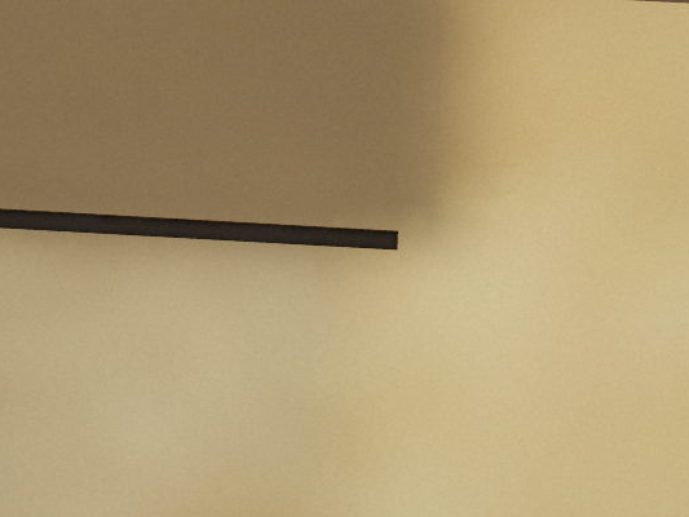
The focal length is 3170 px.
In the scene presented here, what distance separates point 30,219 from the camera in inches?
156.51

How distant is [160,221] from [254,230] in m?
0.117

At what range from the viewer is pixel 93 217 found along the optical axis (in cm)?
396.7

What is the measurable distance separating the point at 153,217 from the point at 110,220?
0.054 meters

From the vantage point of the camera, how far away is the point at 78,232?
13.051 feet

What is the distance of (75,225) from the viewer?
13.039 ft

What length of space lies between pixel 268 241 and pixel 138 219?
0.537ft

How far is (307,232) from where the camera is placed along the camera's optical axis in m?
3.952

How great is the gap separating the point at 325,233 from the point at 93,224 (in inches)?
11.44

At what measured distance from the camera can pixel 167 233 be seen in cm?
396.9

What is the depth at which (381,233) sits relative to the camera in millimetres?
3945

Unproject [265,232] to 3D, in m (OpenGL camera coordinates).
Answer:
(-0.098, 0.033, -3.957)

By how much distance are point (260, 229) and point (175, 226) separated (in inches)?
4.22

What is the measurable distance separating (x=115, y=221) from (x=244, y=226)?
0.163 metres

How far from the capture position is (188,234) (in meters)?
3.967

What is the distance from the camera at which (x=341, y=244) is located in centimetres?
395.6

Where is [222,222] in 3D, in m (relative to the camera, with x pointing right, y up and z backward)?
(-0.151, 0.044, -3.956)

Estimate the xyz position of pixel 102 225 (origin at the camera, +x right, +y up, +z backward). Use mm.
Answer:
(-303, 41, -3971)
